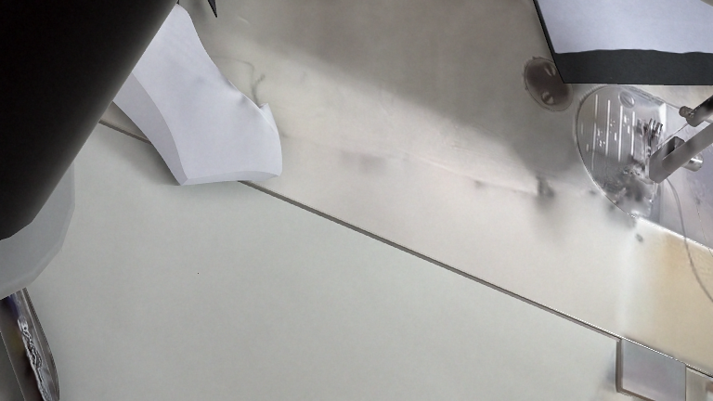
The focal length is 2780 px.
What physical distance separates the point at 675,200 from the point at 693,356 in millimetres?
72

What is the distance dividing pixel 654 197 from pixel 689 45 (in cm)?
8.6

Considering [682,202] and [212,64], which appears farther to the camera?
[682,202]

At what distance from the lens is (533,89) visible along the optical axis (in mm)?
1127

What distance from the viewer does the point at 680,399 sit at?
108.8cm

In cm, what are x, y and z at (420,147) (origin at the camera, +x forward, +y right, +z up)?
(107.9, 2.5, 2.1)

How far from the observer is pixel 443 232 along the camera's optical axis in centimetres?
106.5

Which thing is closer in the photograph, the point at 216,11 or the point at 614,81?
the point at 216,11

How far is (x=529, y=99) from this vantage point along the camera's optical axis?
1124 millimetres

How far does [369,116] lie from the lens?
1073 mm

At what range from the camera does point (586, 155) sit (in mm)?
1126

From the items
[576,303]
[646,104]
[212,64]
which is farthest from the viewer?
[646,104]

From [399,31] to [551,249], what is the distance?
106 millimetres

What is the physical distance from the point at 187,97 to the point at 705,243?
0.250 meters

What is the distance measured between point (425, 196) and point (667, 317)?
0.116 meters

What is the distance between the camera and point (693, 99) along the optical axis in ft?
3.861

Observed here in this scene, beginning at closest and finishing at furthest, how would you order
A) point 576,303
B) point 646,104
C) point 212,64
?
point 212,64 → point 576,303 → point 646,104

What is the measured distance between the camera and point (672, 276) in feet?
3.678

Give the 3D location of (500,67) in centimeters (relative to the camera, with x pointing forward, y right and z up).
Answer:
(112.4, 5.8, 5.4)

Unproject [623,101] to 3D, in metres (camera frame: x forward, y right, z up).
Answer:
(1.153, 0.111, 0.041)

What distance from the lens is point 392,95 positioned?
1084 mm

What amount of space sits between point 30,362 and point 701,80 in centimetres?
37.9

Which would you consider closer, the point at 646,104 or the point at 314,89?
the point at 314,89
